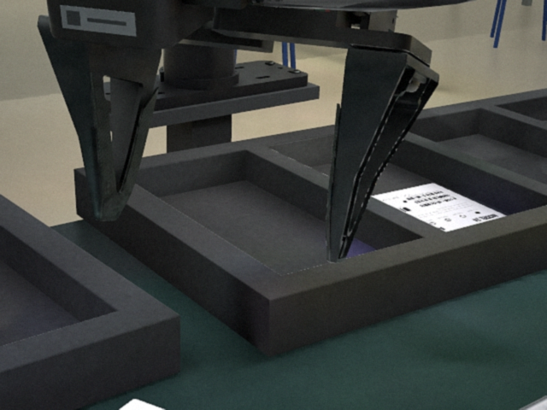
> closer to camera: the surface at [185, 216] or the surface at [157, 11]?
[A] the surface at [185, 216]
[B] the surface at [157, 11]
[B] the surface at [157, 11]
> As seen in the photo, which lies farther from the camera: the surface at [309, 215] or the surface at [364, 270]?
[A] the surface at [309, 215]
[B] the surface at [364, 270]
[A] the surface at [309, 215]
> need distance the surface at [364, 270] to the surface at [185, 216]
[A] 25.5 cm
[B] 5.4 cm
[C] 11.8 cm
[C] 11.8 cm
